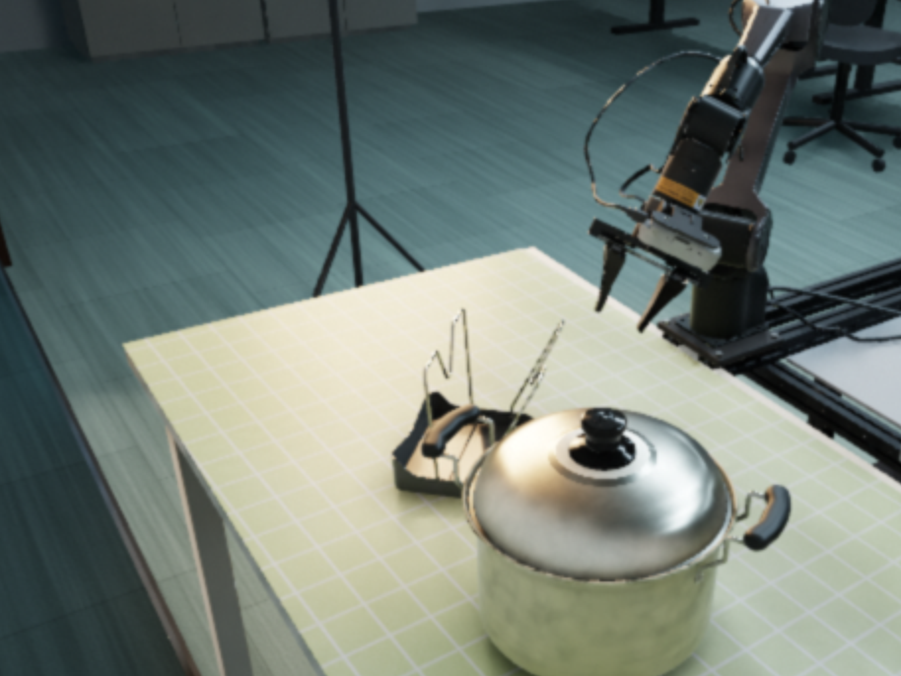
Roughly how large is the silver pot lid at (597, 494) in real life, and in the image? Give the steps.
Physical size ~ 20.8 cm
Opposite edges: (469, 494), (728, 494)
Apparent size = 728 - 469 = 259 px
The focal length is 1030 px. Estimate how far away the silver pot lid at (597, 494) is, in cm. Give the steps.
Distance = focal length * physical size / apparent size = 1030 * 20.8 / 259 = 82.7 cm
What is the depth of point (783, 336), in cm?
135.3
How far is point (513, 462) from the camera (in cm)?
82.0
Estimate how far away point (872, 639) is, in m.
0.894
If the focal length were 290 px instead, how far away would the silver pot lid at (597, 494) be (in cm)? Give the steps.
Distance = focal length * physical size / apparent size = 290 * 20.8 / 259 = 23.3 cm
